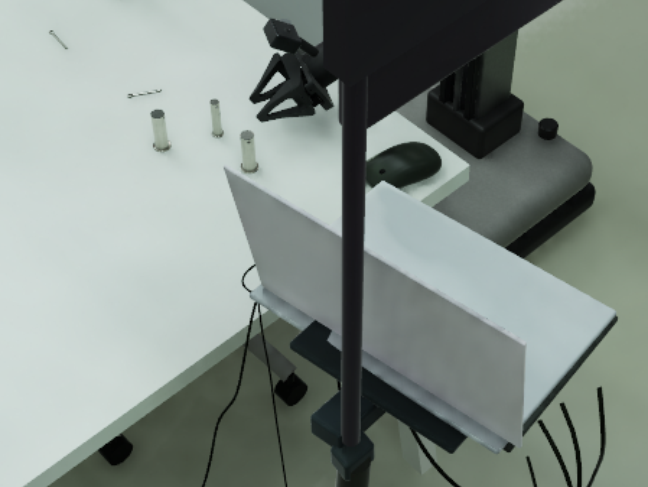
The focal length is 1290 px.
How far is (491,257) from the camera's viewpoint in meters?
1.50

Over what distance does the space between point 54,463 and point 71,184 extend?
1.474 ft

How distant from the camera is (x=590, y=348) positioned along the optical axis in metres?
1.42

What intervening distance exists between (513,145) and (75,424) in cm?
133.1

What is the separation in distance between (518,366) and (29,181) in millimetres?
911

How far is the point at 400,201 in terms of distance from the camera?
1.56 metres

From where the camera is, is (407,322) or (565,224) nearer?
(407,322)

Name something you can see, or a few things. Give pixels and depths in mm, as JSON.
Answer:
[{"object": "laptop", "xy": [502, 322], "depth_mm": 1429}]

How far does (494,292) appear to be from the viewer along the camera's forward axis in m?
1.46

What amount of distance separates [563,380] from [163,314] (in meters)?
0.54

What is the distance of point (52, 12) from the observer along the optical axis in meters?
2.05

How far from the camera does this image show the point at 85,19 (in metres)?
2.04

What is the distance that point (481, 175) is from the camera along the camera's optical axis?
2.56 metres

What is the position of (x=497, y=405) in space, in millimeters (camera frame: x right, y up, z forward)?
(169, -157, 1251)

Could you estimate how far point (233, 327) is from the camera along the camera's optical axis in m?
1.64

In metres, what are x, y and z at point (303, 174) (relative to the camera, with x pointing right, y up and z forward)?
(-0.028, 0.098, 1.815)

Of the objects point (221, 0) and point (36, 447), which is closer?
point (36, 447)

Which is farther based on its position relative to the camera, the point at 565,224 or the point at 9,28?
the point at 565,224
